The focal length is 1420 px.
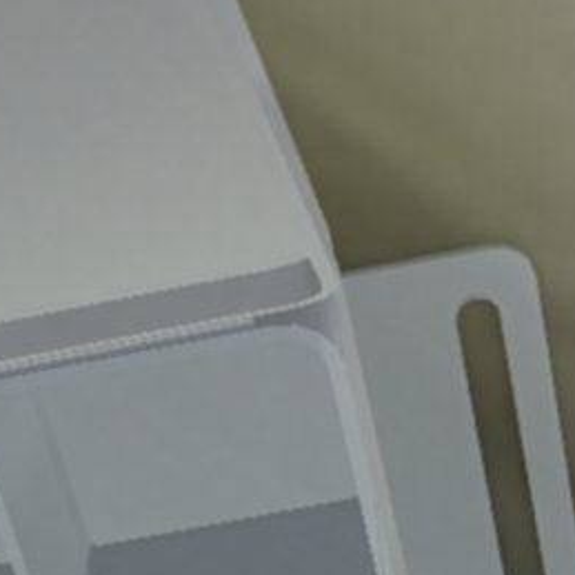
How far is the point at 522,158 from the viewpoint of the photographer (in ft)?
0.443

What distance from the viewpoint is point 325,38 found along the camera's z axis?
0.427ft

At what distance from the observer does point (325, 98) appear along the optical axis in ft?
0.435

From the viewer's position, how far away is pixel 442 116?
0.437 ft

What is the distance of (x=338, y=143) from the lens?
0.134 metres

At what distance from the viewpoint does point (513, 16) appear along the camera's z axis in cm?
12.9

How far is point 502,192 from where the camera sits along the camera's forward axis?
13.7 cm

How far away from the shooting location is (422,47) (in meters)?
0.131

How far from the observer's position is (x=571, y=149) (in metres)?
0.135
